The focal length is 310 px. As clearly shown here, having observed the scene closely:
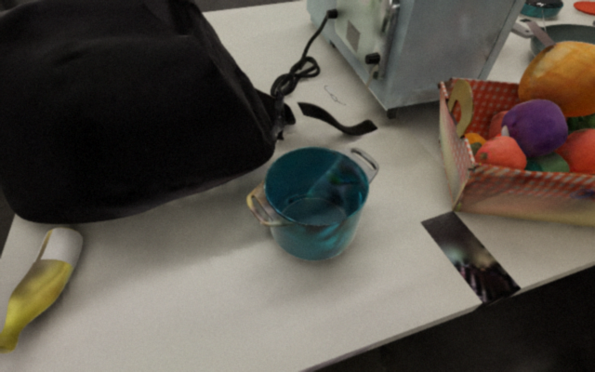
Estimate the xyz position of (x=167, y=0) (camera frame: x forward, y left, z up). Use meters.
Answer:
(0.455, 0.190, 0.272)

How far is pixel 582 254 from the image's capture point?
1.208ft

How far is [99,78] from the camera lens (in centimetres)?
30.0

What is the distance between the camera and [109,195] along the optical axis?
12.63 inches

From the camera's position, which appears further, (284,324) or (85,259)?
(85,259)

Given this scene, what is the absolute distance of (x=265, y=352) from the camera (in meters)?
0.30

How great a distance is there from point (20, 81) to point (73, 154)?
0.350ft

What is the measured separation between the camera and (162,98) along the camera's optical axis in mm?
314

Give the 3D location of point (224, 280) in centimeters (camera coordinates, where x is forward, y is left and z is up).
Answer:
(34.9, 8.2, -10.6)

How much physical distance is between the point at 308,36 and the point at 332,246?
606 millimetres

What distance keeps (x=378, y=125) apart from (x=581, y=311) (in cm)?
113.7

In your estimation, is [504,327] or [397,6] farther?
[504,327]

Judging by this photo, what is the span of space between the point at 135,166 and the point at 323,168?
0.21m

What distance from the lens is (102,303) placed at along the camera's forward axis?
33.2 cm

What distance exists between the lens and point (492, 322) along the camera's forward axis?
1.05m

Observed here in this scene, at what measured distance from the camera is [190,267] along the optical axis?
36.0 centimetres

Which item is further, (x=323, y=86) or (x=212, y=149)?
(x=323, y=86)
